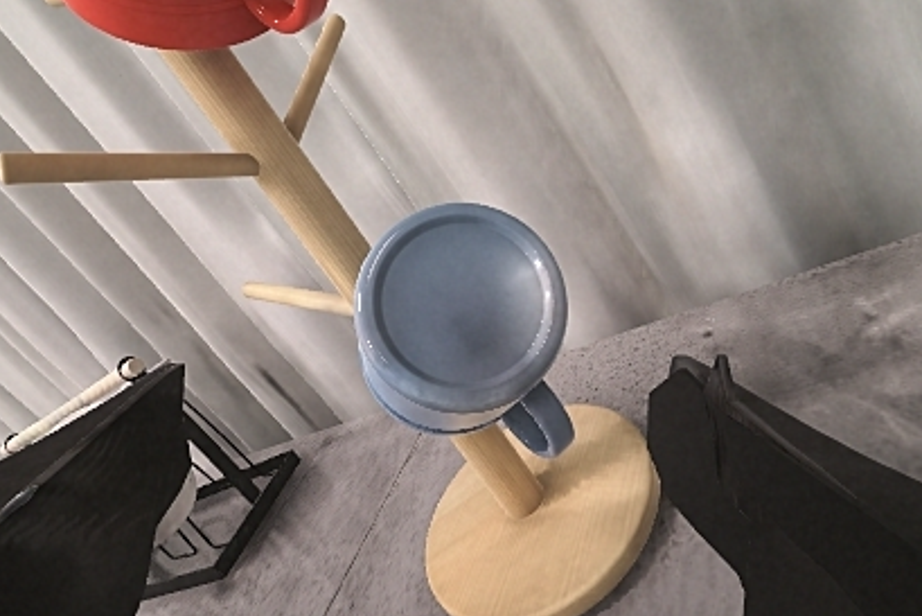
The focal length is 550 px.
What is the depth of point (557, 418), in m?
0.17
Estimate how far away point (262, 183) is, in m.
0.22
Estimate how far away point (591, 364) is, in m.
0.38
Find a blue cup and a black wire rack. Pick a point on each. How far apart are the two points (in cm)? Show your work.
Blue cup: at (424, 346), depth ≈ 15.6 cm
Black wire rack: at (246, 486), depth ≈ 48.8 cm
Gap in the image plane ≈ 23.4 cm
Depth gap = 48.8 - 15.6 = 33.2 cm
Total distance = √(gap in the image plane² + depth gap²) = √(23.4² + 33.2²) = 40.6 cm
